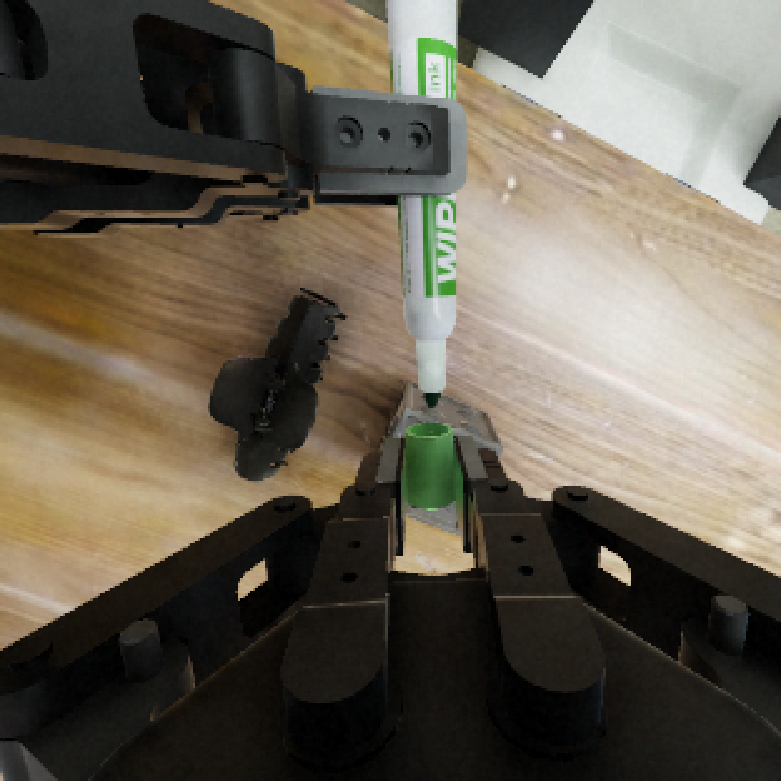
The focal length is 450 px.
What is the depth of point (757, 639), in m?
0.071
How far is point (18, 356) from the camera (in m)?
0.254
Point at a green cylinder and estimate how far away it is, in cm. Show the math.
Position in the image: (429, 469)
Edges: (430, 423), (430, 510)
Span in pixels = 510 - 423 = 87 px
Real span ~ 2.9 cm
Distance = focal length * real span / span in pixels = 450 * 2.9 / 87 = 15.0 cm
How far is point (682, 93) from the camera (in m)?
0.714
